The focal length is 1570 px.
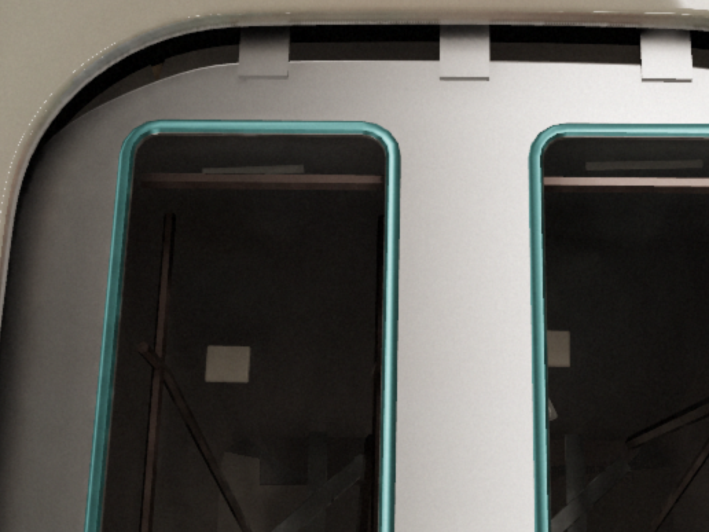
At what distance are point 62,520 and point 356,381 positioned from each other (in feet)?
0.318

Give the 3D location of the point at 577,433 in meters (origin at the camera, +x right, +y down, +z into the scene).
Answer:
(0.037, 0.028, 0.261)

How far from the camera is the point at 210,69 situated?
0.543 ft

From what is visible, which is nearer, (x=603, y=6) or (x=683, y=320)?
(x=603, y=6)

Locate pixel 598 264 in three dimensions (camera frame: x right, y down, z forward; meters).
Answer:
(0.031, 0.000, 0.196)

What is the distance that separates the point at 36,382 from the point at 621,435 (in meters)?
0.134

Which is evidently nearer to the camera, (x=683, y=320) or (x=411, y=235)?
(x=411, y=235)

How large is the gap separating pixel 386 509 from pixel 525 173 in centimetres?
3.8

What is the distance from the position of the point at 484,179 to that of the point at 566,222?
0.028 m

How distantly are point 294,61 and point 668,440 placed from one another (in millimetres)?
119

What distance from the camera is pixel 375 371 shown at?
17.2 cm

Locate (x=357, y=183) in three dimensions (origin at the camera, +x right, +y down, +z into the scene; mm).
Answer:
(0, -9, 164)

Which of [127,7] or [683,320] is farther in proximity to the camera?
[683,320]

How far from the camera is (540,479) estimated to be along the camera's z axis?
146mm

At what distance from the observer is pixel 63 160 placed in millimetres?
162

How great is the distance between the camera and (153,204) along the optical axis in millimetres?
181

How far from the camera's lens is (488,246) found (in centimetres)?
15.6

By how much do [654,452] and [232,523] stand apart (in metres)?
0.072

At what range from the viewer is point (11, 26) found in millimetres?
162

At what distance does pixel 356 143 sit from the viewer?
6.61 inches

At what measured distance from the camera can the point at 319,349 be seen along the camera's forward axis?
0.227 m
